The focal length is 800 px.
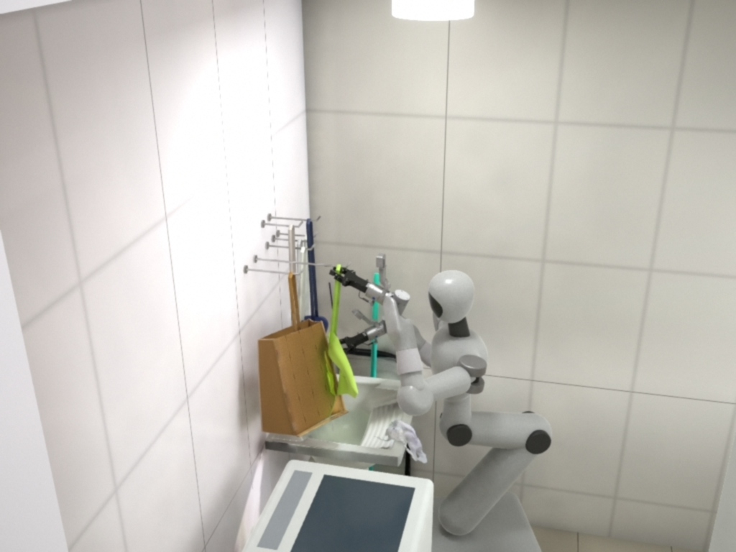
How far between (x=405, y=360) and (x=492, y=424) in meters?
0.734

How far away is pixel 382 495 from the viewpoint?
9.011 ft

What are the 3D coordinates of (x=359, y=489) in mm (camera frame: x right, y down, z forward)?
(-31, 736, 2778)

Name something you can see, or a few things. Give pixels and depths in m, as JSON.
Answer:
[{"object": "brown bag", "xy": [293, 402], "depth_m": 2.905}, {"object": "green cloth", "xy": [338, 356], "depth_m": 3.039}, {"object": "white cloth", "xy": [410, 434], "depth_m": 3.262}]

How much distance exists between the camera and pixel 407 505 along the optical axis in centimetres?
270.0

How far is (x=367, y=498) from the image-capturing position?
273.4 cm

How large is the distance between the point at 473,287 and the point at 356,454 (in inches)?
32.14

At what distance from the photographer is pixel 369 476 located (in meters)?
2.838

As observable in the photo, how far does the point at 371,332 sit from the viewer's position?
3.547m

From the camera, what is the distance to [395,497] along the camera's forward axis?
2.740m

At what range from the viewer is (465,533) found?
3.529 metres

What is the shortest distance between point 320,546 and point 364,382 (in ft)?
3.993

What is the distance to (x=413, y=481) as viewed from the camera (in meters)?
2.815

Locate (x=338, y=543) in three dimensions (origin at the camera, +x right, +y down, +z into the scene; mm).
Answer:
(-92, 846, 2541)

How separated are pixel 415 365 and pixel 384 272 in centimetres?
34.4

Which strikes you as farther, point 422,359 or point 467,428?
point 422,359

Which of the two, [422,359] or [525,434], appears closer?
[525,434]

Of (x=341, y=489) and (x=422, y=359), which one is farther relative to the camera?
(x=422, y=359)
